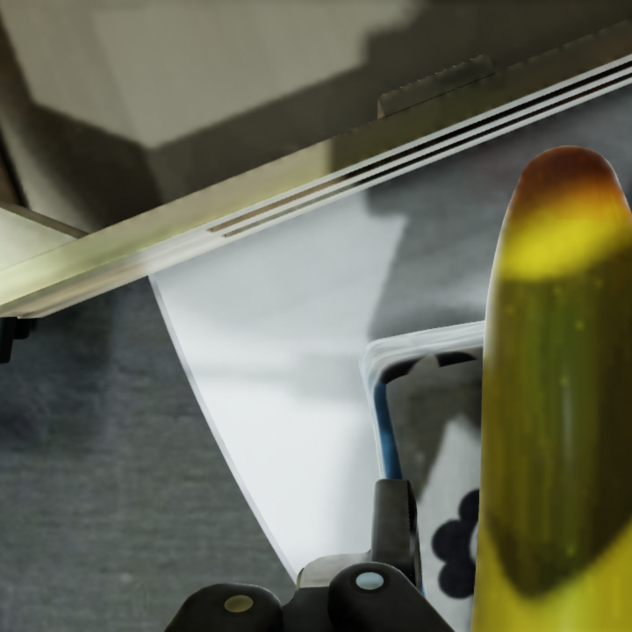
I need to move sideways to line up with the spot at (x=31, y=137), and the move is 150 mm to the left.
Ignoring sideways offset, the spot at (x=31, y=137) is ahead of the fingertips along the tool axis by 105 mm.
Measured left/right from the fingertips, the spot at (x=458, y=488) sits 18 mm to the left.
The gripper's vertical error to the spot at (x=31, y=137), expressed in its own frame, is 78 mm up.
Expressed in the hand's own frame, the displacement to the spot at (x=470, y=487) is 16 mm to the left, 0 mm up and 12 mm forward.
